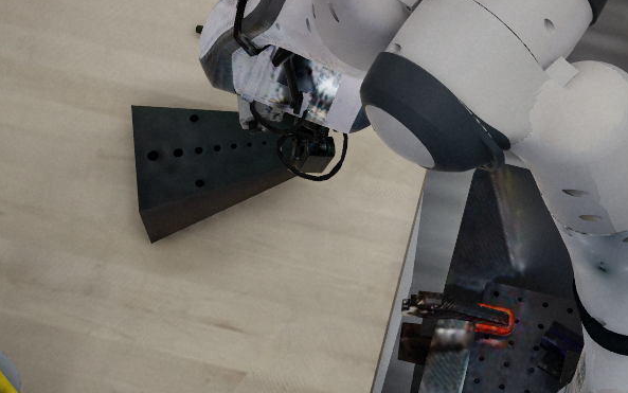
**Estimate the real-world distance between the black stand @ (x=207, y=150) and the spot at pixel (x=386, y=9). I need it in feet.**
2.2 ft

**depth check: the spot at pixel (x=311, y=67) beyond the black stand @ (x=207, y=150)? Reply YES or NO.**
NO

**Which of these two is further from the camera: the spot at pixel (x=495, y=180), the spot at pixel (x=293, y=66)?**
The spot at pixel (x=495, y=180)

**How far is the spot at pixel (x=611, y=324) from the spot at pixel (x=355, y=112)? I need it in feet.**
1.2 ft

